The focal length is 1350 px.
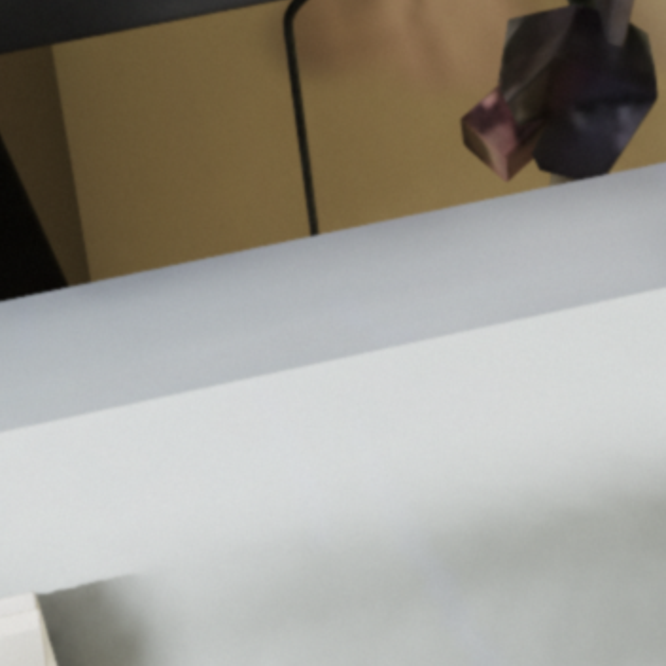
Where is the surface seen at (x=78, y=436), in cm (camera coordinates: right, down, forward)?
(-4.7, 1.9, 25.4)

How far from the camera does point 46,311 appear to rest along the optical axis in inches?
10.90

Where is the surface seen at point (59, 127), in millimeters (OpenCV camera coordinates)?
(-227, -171, 1140)

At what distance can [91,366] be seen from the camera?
0.264 metres

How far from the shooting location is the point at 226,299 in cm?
27.3

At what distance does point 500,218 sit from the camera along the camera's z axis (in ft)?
0.922

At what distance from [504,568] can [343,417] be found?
42 millimetres

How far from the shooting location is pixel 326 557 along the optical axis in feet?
0.787

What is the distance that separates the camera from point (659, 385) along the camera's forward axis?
25.2 centimetres

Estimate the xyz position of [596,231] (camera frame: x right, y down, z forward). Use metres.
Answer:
(0.054, -0.021, 0.274)

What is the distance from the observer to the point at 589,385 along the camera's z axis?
0.253 meters

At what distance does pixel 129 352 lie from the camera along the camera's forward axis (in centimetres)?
26.5

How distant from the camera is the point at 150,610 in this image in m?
0.237
